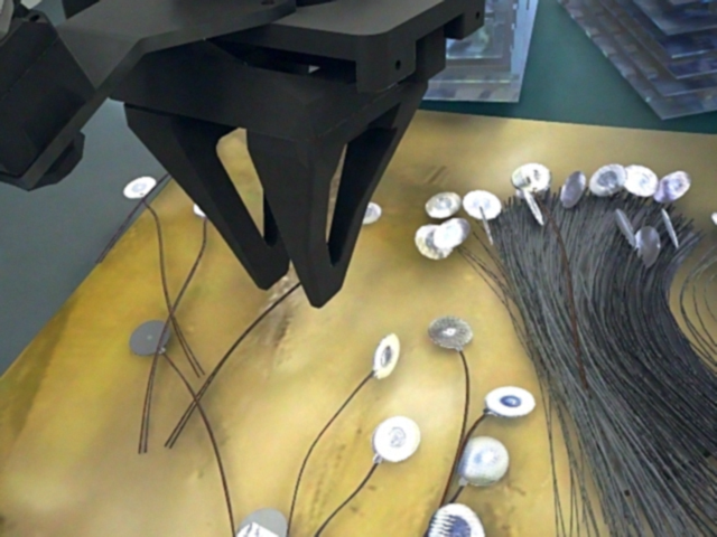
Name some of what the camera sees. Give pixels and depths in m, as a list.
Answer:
- white disc (195, 209): 0.353 m

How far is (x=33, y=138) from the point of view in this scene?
146 mm

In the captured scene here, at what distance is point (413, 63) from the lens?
18.5 cm

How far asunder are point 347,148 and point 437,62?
0.040 m

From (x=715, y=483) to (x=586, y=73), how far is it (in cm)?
25.4

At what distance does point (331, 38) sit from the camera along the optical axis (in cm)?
17.3

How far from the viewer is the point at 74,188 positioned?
68.63 inches

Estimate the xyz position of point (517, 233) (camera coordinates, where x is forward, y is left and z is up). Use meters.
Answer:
(0.308, -0.063, 0.014)

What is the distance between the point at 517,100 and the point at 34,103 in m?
0.296

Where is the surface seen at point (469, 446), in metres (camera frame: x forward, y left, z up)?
(0.241, -0.034, -0.055)

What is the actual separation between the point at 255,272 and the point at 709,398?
150 millimetres

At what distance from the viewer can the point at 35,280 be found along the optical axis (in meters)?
1.514

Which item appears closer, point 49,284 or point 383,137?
point 383,137

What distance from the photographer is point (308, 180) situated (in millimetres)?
199

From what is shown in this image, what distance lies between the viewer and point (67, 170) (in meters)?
0.159

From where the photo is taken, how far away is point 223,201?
0.776ft

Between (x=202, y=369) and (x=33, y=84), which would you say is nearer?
(x=33, y=84)

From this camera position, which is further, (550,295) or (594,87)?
(594,87)
